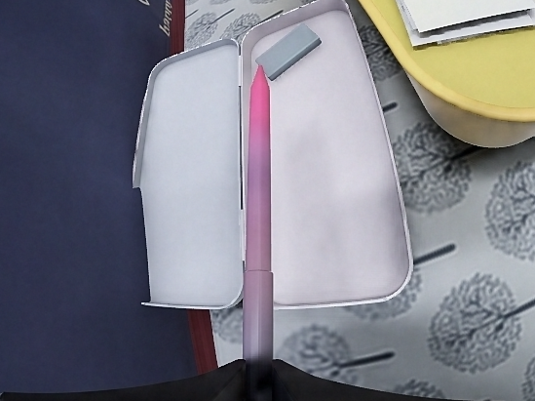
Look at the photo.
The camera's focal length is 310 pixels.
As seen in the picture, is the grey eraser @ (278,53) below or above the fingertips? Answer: In the picture, the grey eraser @ (278,53) is above the fingertips.
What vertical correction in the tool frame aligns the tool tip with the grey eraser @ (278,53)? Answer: Move 16.6 centimeters up.
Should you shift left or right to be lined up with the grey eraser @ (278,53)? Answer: From what I can see, right.
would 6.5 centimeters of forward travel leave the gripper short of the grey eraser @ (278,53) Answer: yep
